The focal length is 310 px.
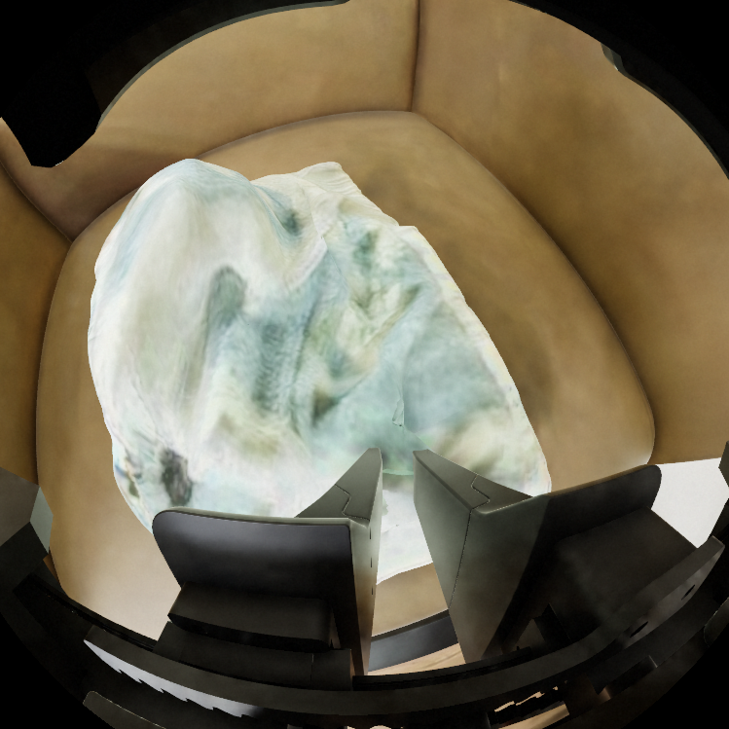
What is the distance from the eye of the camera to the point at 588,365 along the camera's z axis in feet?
0.559

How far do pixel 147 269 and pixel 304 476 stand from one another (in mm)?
93

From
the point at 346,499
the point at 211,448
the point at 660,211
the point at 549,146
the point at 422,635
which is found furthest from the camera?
the point at 422,635

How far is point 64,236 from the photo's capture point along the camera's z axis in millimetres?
271

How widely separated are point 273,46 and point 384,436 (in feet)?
1.276

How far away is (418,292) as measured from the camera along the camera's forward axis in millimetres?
130

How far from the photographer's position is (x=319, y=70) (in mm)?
237

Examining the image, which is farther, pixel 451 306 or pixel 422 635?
pixel 422 635

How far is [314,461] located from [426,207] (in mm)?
195

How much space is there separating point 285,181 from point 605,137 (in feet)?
0.747

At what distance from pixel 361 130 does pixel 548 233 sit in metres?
0.222

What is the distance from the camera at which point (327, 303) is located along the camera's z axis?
0.133 meters

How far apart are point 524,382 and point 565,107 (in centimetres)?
22.5

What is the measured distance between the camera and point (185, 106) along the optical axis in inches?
8.37

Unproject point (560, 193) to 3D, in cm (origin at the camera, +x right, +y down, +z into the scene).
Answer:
(17.1, -15.1, 20.0)

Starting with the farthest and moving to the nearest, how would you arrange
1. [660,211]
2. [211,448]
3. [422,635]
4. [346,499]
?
[422,635] > [660,211] > [211,448] > [346,499]

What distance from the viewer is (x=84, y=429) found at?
151 millimetres

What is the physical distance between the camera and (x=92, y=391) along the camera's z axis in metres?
0.160

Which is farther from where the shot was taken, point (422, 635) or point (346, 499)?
point (422, 635)

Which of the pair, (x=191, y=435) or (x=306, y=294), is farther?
(x=306, y=294)

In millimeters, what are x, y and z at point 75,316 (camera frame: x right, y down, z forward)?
(-269, -44, 191)

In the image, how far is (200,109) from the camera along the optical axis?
22.5 cm

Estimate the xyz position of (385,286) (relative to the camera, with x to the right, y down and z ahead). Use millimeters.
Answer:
(10, -35, 135)
